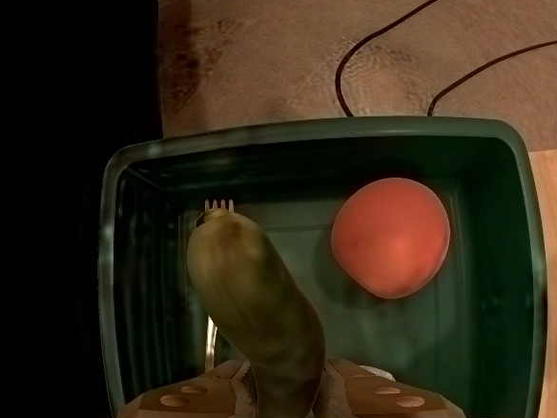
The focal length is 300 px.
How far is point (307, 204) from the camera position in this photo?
0.736ft

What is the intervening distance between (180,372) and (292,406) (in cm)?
13.7

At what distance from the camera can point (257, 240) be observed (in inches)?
3.58

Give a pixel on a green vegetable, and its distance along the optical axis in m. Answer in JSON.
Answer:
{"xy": [295, 338], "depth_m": 0.091}

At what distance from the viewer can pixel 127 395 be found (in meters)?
0.140

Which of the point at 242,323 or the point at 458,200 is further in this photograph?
the point at 458,200

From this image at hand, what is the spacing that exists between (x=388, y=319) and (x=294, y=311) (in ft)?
0.451

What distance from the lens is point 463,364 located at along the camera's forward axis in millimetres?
182

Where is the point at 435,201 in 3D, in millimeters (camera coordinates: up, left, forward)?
(5, -86, 152)

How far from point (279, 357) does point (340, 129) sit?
115 millimetres

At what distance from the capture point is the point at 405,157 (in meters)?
0.179

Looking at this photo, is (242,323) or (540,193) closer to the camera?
(242,323)

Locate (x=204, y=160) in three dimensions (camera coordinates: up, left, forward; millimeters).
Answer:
(29, 43, 174)

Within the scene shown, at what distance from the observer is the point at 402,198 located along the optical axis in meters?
0.149

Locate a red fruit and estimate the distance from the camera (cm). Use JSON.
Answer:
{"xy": [383, 218], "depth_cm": 14.7}

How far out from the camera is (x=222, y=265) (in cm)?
8.4

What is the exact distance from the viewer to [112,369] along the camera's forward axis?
5.52 inches

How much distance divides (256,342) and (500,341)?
0.171 meters

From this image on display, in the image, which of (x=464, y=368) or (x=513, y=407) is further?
(x=464, y=368)
